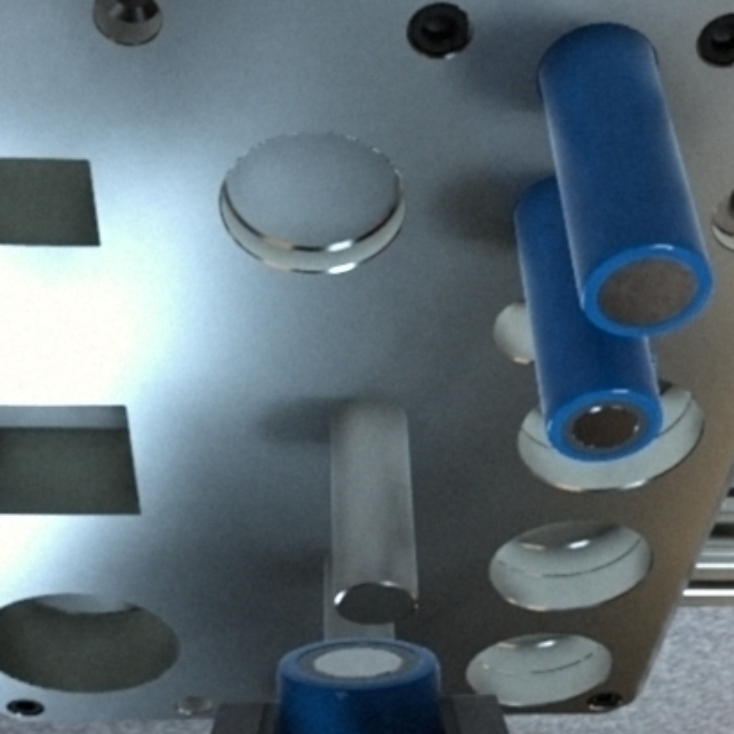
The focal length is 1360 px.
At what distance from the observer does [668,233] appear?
0.179m

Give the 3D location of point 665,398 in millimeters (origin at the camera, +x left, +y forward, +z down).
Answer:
(-67, 305, 7)

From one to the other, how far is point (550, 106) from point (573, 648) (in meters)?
0.214

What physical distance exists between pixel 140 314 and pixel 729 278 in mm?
109

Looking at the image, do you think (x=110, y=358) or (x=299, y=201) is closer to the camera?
(x=299, y=201)

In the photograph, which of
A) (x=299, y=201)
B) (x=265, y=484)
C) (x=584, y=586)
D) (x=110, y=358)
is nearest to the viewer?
(x=299, y=201)

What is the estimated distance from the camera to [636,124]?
0.194 metres

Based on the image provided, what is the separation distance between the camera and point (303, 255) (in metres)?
0.249

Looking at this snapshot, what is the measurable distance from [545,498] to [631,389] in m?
0.105

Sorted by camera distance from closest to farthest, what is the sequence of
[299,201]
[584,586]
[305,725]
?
[305,725]
[299,201]
[584,586]

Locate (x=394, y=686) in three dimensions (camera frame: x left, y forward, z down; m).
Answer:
(-0.003, 0.142, 0.034)

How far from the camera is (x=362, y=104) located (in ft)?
0.716

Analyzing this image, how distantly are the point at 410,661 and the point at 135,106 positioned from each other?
108 mm

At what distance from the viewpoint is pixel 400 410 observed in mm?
275

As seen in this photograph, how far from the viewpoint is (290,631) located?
0.341m

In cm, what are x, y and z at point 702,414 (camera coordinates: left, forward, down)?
(-7.0, 28.1, 1.0)

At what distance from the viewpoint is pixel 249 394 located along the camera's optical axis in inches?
10.68

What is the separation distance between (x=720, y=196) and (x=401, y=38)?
0.065 meters

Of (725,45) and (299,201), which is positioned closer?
(725,45)

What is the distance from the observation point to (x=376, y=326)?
10.14 inches

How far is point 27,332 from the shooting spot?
0.839ft

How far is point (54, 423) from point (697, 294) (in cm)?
17.7

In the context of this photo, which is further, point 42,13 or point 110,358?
point 110,358
